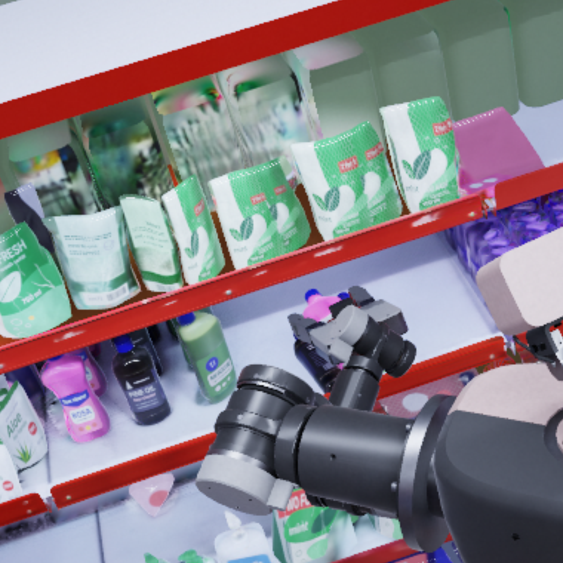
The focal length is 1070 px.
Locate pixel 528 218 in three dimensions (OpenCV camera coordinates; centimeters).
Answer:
(45.3, -11.6, 194.6)

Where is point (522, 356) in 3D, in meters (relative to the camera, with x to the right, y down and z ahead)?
(0.486, 0.151, 2.141)

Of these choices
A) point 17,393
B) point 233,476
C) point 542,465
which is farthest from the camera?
point 17,393

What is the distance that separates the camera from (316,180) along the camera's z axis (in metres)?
1.685

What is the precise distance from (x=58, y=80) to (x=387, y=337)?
0.611 meters

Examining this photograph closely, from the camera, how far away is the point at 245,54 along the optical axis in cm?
152.7

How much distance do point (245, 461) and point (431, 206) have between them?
714mm

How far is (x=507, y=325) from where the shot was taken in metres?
0.929

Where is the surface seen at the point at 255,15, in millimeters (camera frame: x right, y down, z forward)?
(-39, -399, 1608)

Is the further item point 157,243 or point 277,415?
point 157,243

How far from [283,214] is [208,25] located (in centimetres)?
31.3

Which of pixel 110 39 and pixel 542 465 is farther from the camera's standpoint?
pixel 110 39

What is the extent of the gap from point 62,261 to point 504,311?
37.56 inches

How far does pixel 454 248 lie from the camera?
2.196 metres

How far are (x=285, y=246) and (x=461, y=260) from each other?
21.34 inches

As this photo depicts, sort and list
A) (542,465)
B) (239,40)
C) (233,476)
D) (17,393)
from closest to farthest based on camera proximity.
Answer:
(542,465), (233,476), (239,40), (17,393)

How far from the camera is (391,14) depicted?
1.541m

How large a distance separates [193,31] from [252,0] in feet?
0.379

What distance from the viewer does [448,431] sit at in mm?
1032

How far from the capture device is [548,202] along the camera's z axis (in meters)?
2.048

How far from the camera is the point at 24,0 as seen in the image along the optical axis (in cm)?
189.9

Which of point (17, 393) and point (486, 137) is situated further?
point (17, 393)

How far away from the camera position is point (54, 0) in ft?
6.117
